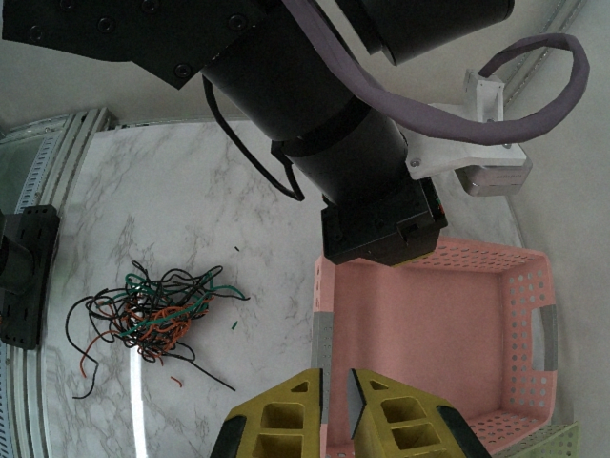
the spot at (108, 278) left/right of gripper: left
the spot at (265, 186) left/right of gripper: left
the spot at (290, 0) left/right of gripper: left
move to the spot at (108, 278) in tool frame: left 25.0 cm, down 9.8 cm, forward 16.6 cm
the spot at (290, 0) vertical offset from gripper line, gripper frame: up 11.8 cm
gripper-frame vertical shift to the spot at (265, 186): down 3.5 cm
